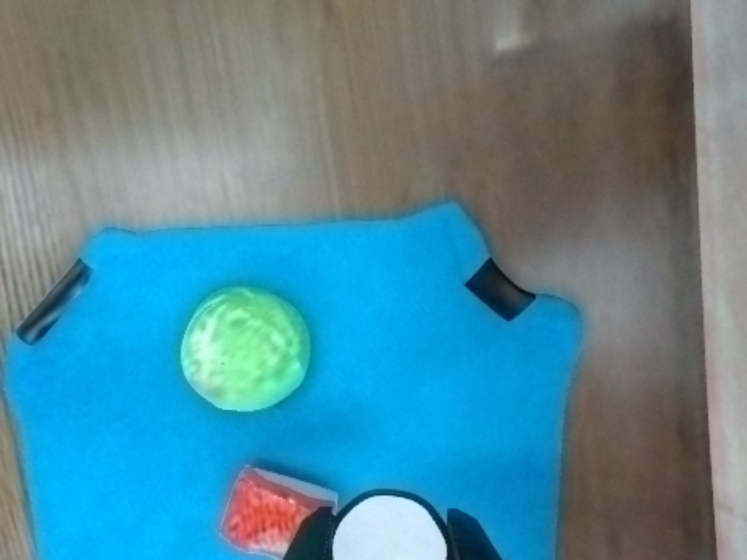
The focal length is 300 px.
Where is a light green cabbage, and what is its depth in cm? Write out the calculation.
Pixel: (244, 339)
Endpoints: (245, 287), (245, 411)
Apparent size = 411 − 287 = 124 px
Real size ≈ 5.8 cm
Distance = focal length × real size / apparent size = 300 × 5.8 / 124 = 14.0 cm
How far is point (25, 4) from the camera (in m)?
0.145
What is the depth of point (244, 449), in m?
0.162
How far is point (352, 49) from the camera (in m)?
0.143
